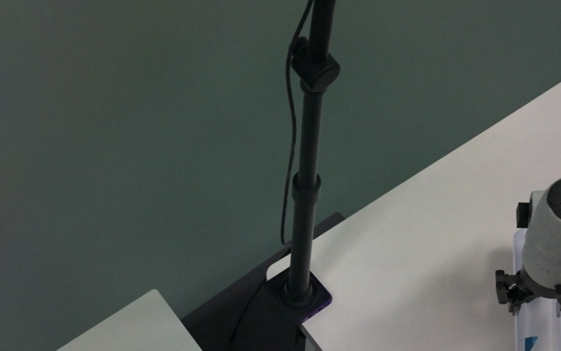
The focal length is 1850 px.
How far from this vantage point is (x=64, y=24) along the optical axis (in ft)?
11.845

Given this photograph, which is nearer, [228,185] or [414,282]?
[414,282]

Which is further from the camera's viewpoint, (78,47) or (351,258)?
(78,47)

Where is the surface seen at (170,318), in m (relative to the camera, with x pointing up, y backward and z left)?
(-0.195, -2.521, 0.151)

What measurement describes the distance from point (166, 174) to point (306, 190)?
125.7 cm

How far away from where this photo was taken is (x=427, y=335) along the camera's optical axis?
2.519 metres

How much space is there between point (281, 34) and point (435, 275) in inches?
45.26

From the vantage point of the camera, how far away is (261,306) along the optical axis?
113.82 inches

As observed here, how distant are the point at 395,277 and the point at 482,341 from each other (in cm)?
15.0

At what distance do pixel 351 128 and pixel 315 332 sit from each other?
1050 mm

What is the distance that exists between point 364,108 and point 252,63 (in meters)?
0.235

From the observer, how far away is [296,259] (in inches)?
94.98

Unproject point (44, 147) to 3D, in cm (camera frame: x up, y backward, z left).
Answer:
(5.2, -348.5, 44.7)

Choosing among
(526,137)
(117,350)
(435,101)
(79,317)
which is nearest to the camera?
(117,350)

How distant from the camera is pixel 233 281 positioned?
11.050 ft

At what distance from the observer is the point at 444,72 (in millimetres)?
3580

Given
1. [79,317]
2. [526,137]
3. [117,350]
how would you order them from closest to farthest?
1. [117,350]
2. [526,137]
3. [79,317]

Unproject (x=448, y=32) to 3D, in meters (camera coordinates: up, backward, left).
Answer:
(0.281, -3.622, -0.330)

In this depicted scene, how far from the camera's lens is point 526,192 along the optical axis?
8.604 ft

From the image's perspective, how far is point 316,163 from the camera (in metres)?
2.185

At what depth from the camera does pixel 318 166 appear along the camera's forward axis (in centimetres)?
348.0

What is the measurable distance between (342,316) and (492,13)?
1.272 meters
